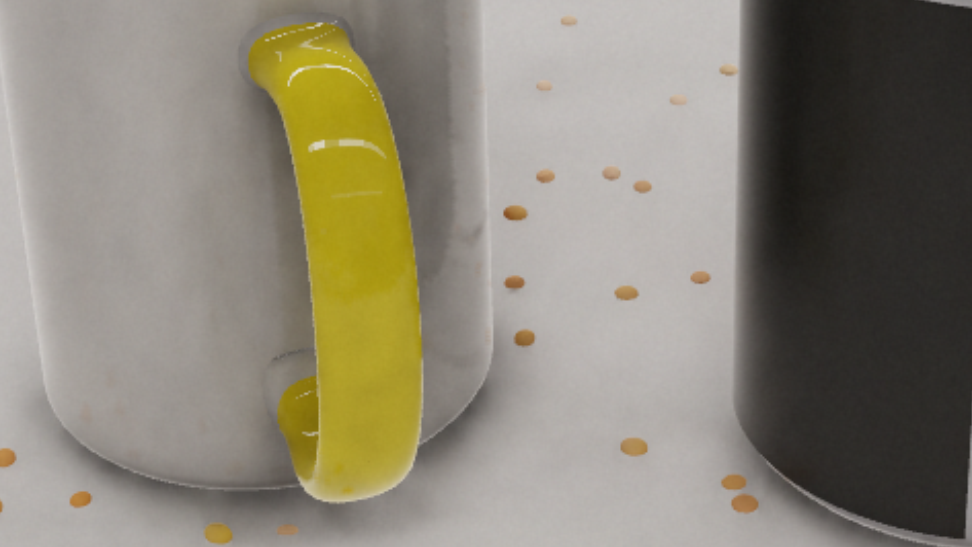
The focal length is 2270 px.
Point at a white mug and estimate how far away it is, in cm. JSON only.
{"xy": [218, 243], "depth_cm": 36.1}
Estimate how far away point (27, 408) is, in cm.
40.8
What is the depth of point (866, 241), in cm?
35.0
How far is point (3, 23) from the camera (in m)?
0.36
